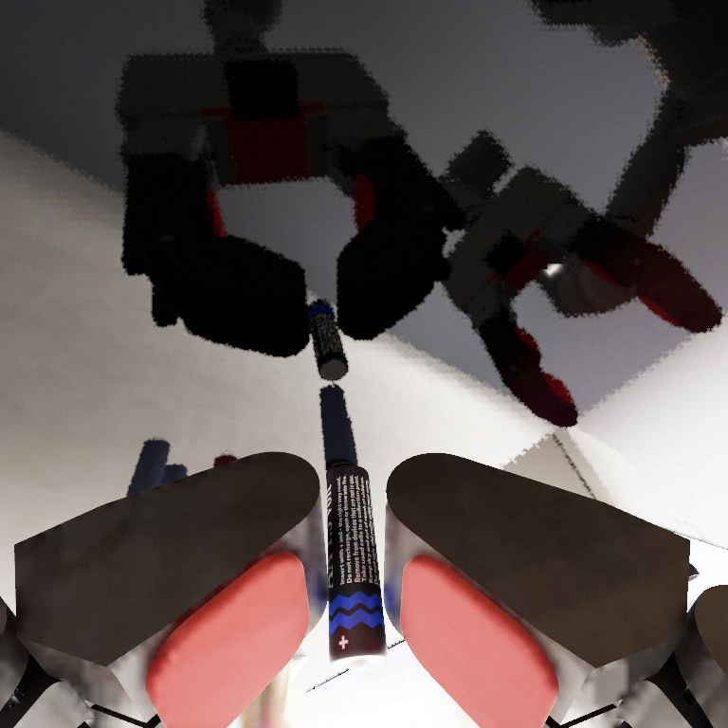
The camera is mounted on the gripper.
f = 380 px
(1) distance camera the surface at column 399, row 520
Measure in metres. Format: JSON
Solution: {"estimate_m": 0.074}
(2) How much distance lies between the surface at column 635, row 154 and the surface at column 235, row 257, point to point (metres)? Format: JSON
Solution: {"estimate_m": 0.104}
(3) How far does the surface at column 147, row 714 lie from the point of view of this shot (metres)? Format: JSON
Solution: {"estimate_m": 0.061}
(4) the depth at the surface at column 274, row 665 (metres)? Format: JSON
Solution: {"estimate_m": 0.080}
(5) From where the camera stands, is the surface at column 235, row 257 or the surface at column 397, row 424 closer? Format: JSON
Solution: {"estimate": "surface at column 235, row 257"}
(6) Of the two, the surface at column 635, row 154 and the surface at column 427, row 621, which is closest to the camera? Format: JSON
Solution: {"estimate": "surface at column 427, row 621"}
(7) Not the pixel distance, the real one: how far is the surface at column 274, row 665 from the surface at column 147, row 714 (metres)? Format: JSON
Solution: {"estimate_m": 0.026}
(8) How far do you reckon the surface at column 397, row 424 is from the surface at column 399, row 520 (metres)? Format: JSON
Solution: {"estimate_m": 0.077}
